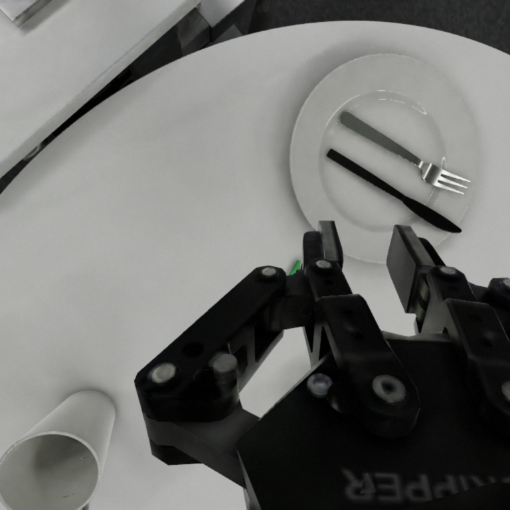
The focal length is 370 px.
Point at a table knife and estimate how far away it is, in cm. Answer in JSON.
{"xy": [439, 224], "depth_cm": 47.6}
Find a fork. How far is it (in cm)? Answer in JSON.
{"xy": [348, 120], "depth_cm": 45.1}
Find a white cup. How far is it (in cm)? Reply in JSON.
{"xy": [40, 459], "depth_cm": 38.2}
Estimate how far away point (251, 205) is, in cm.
45.5
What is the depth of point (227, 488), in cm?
48.8
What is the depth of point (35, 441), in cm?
38.0
